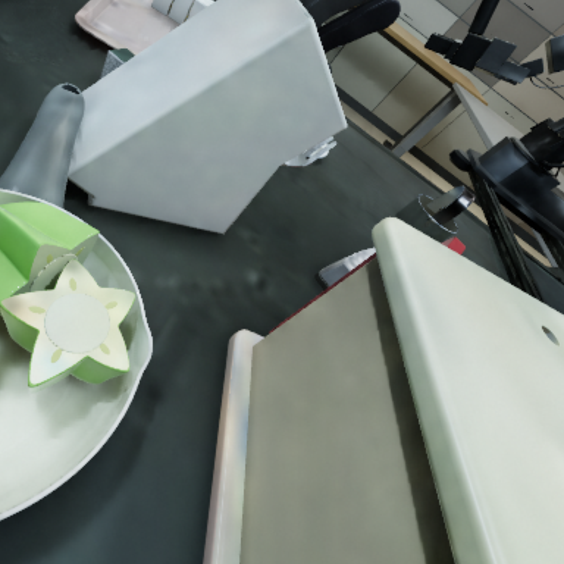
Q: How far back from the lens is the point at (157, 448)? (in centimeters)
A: 16
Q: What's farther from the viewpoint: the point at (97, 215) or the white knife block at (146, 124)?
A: point at (97, 215)
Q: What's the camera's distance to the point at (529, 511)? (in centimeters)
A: 9
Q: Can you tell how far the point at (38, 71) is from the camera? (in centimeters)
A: 22
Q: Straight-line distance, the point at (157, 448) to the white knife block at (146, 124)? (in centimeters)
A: 14
